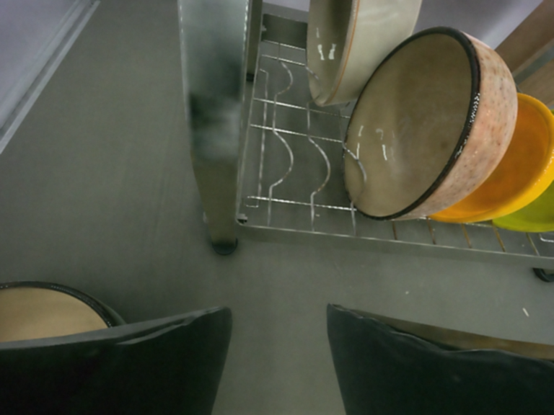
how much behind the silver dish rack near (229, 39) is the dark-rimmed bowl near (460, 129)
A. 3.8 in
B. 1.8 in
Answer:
A.
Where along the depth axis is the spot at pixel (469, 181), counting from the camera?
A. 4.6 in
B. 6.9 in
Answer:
A.
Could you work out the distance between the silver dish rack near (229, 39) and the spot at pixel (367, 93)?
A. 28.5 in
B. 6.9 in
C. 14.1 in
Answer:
B.
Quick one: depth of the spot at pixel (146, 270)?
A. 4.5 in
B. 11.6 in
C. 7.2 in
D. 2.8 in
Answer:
C.
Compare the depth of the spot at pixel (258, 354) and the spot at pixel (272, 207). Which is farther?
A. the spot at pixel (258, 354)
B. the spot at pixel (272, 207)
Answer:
B.
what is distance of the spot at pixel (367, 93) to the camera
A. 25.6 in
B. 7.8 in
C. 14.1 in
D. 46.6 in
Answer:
B.
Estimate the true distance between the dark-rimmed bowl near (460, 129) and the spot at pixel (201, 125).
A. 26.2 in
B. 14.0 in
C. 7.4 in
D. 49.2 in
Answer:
C.
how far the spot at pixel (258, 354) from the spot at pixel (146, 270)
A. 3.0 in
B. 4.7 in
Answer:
B.
